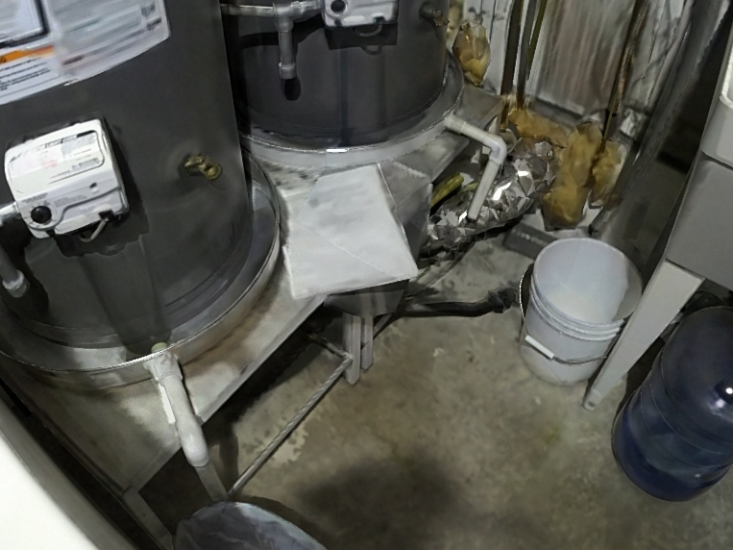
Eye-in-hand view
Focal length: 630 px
Tell me the distance from the camera to pixel (586,27). I need it in feet. Format: JSON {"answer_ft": 4.0}
quick q: pixel (323,471) under 8 feet from the cam? Format: JSON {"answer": true}
Let me know the depth of the white bucket at (578,273). I need it in feet. Format: JSON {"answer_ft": 4.6}
Camera distance of pixel (287,20)? I need it in feet. Format: JSON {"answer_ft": 3.1}
The blue water jug at (730,367) is how far from the camera? I need it in feet. Format: JSON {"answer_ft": 3.1}
